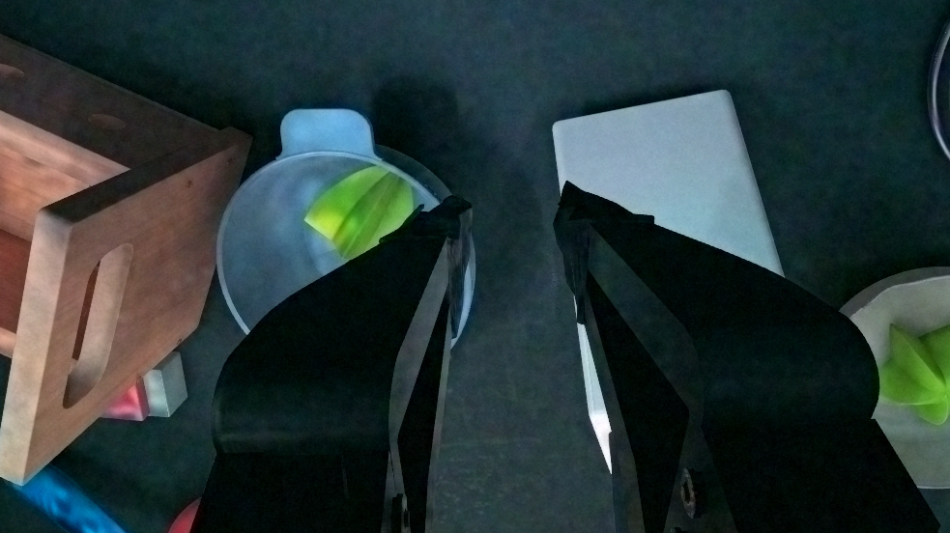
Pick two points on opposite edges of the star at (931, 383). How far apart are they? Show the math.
Actual size ≈ 4.4 cm
Edges: (931, 331), (932, 423)
Size in the image = √((932 − 931)² + (423 − 331)²) = 92 px
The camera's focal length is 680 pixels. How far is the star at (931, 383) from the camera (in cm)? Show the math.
Distance = focal length × actual size ÷ size in the image = 680 × 4.4 ÷ 92 = 32.5 cm
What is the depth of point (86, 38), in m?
0.339
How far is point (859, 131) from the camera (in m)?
0.308
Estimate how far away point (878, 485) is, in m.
0.068
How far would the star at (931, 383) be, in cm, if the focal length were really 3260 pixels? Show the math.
Distance = focal length × actual size ÷ size in the image = 3260 × 4.4 ÷ 92 = 155.9 cm
